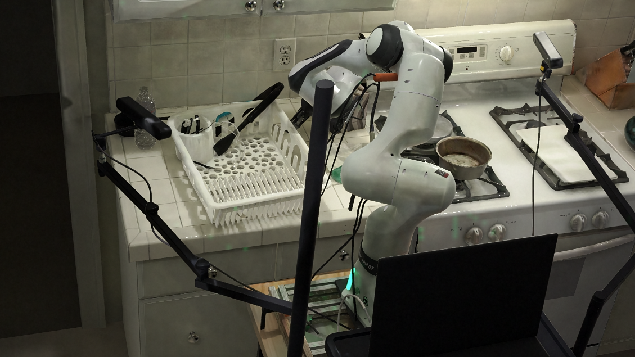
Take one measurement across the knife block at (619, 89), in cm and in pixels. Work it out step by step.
True size ≈ 20.2 cm
Endpoints: (598, 59), (632, 108)
Size in pixels = √((632 - 598)² + (108 - 59)²) = 60 px
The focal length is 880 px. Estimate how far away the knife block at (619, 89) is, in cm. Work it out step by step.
Depth = focal length · true size / size in pixels = 880 · 20.2 / 60 = 296.3 cm
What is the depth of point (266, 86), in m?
2.802
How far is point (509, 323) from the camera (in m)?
1.780
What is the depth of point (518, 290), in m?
1.746
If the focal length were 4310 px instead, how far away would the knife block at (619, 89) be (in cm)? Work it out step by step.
Depth = focal length · true size / size in pixels = 4310 · 20.2 / 60 = 1451.0 cm
